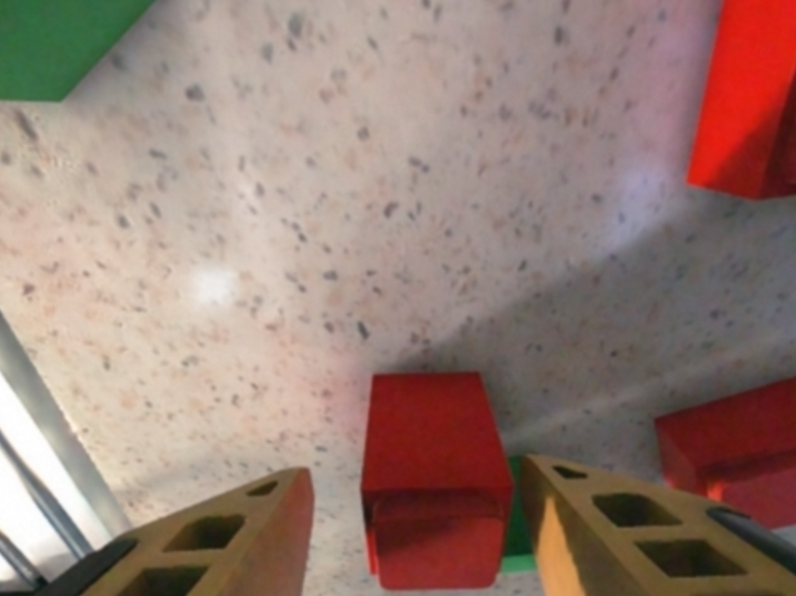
The side-to-side move that centers the gripper on the spot at pixel (x=134, y=302) is 7.3 centimetres to the left.
The straight-line distance between the gripper tips and the spot at pixel (x=725, y=74) is 10.7 centimetres.
Seen from the hand camera, aiming at the spot at pixel (x=134, y=302) calls for a shift up.
